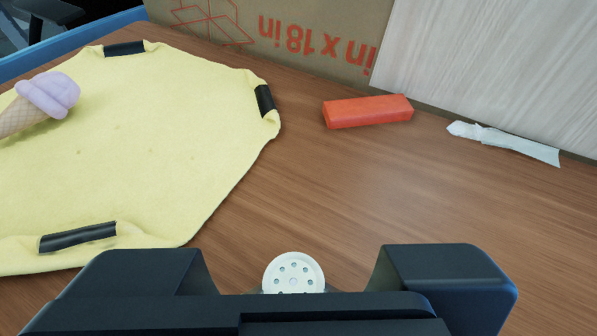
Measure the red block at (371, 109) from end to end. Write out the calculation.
Physical size ≈ 9.0 cm
Endpoints: (323, 115), (411, 105)
Apparent size = √((411 - 323)² + (115 - 105)²) = 89 px
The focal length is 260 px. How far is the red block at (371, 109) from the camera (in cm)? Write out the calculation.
Distance = focal length · physical size / apparent size = 260 · 9.0 / 89 = 26.3 cm
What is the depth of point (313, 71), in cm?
32.5
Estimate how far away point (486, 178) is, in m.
0.229
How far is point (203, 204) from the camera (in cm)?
20.7
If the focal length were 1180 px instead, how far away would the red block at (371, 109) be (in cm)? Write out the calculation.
Distance = focal length · physical size / apparent size = 1180 · 9.0 / 89 = 119.3 cm
